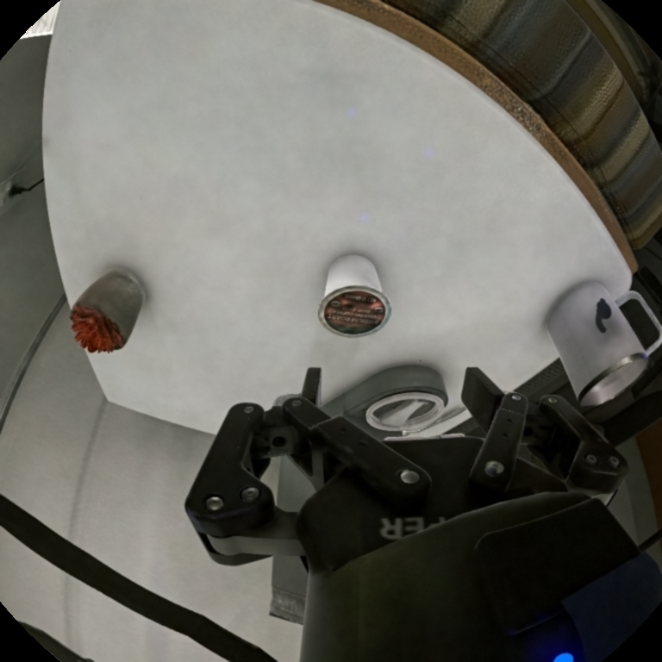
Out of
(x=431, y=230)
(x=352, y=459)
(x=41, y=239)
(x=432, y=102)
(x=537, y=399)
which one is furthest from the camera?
(x=537, y=399)

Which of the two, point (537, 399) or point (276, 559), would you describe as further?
point (537, 399)

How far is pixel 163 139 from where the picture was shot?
0.460 ft

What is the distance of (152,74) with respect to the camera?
105mm

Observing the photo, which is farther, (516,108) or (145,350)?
(145,350)

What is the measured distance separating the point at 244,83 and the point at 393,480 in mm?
197

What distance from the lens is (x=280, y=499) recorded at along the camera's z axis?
1.206ft

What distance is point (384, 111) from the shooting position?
135mm

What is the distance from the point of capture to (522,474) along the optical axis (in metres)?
0.069

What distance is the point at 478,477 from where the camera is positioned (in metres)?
0.065

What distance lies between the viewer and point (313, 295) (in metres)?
0.245

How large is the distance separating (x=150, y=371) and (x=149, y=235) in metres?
0.223

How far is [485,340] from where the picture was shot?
288mm

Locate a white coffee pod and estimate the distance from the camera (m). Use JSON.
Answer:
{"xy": [341, 311], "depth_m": 0.196}

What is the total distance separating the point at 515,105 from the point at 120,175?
29.3 centimetres

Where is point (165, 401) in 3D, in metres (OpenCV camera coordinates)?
(-0.265, 0.112, 0.410)

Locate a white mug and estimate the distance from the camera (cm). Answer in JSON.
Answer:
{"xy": [585, 341], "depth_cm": 19.8}

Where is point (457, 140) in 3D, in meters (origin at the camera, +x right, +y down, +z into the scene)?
(0.078, -0.118, 0.145)

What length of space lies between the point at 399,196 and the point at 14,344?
92.1 cm

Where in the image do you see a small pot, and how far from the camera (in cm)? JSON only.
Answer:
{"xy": [110, 300], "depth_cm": 19.1}
